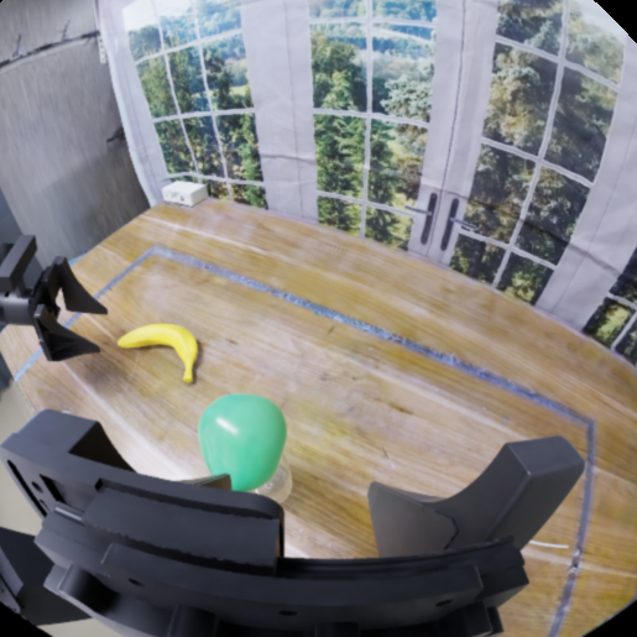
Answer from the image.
The additional distance from the camera to the white box seen at [177, 193], beyond the point at [508, 196], is 12.3in.
Looking at the green rounded toy seen at [230, 432] and the yellow toy banana seen at [170, 337], what sits nearer the lens is the green rounded toy.
Checking the point at [161, 156] against the point at [422, 189], the farther from the camera turns out to be the point at [161, 156].
The point at [319, 207] is at a depth of 28.2in.
From the look of it, the point at [239, 464] is 7.2in from the camera.
From the camera's viewpoint, the closer of the point at [401, 442] and the point at [574, 376] is the point at [401, 442].
Measured in 3D, the distance from the point at [574, 376] to the green rounded toy seen at [230, 432] is 25.5in.
